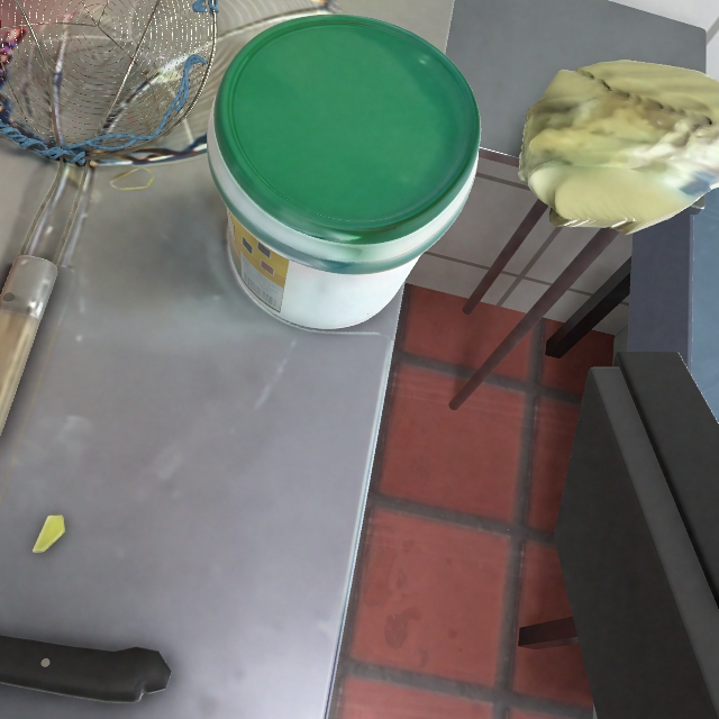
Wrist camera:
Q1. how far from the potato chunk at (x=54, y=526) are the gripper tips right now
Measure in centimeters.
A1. 42.6 cm

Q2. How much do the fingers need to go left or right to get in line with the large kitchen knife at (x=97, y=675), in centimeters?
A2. 12.8 cm left

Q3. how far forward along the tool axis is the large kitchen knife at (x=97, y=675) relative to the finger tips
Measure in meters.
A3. 0.181 m

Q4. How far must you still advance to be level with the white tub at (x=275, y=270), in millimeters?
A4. 361 mm

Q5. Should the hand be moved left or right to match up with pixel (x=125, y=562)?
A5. left

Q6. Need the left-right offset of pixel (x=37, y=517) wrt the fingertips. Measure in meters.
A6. 0.176 m left

